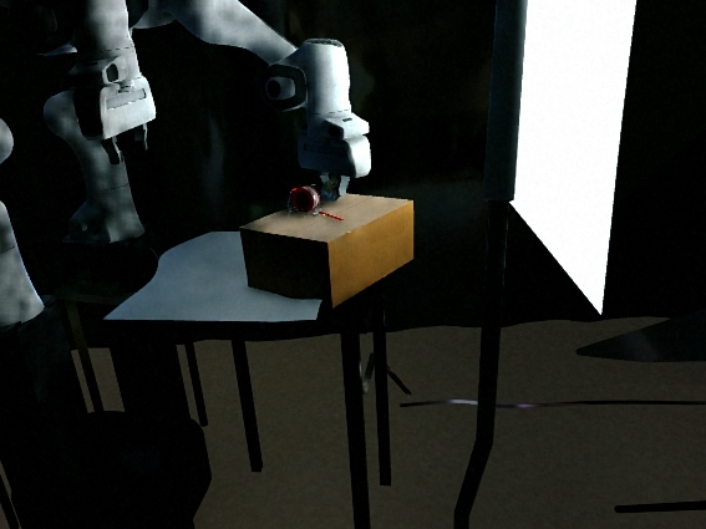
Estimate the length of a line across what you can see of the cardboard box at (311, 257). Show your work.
Physical span ≈ 34.6 cm
Opposite edges: (246, 274), (413, 232)
Span in pixels = √((413 - 246)² + (274 - 232)²) = 172 px
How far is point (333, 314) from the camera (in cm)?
105.1
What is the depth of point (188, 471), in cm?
162.4
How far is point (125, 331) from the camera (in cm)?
169.0
